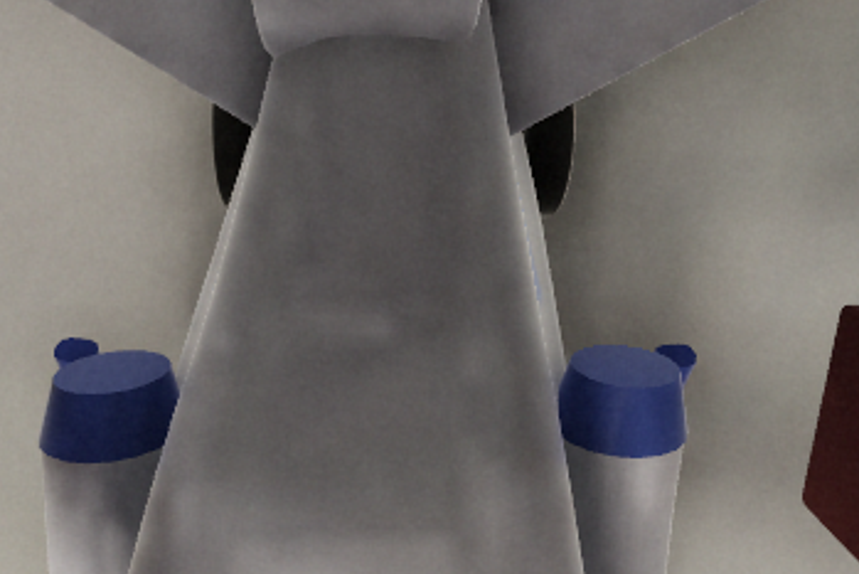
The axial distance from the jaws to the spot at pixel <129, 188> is 5.8 centimetres.
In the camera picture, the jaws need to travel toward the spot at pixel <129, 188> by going up.
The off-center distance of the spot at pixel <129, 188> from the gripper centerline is 4.6 centimetres to the left.
